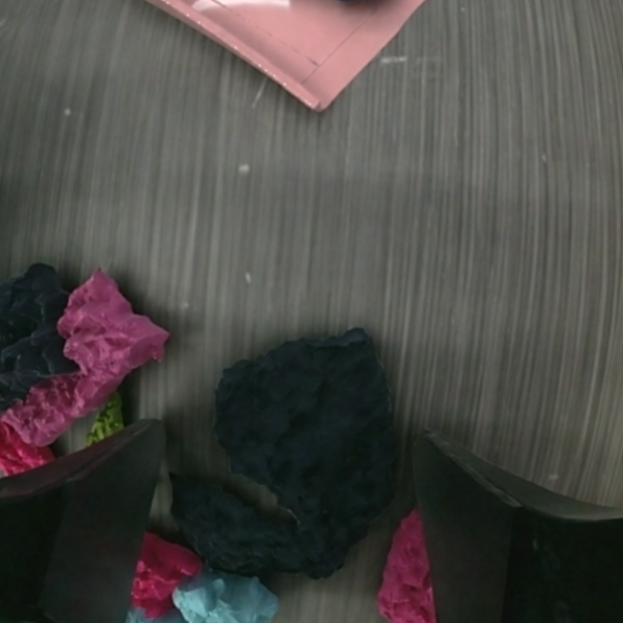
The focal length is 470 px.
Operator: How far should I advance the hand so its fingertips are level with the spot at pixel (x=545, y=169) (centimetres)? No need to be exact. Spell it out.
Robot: Six centimetres
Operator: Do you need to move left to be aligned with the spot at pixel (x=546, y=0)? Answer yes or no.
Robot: No
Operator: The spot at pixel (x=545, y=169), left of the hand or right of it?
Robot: Right
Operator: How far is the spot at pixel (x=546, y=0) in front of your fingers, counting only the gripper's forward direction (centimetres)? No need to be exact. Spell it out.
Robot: Eleven centimetres
